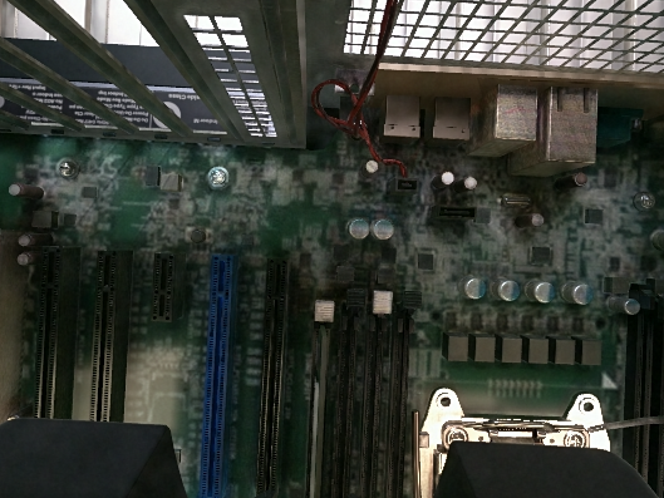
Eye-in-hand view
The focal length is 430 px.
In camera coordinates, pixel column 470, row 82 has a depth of 14.1 cm.
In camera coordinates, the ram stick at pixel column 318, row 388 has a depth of 14.6 cm.
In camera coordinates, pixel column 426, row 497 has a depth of 16.9 cm.
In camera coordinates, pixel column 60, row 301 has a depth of 15.5 cm.
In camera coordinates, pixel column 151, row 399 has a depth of 16.7 cm.
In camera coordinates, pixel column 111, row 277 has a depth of 15.4 cm.
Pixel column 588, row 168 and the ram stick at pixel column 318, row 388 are 13.7 cm apart.
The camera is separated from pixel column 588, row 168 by 17.4 cm.
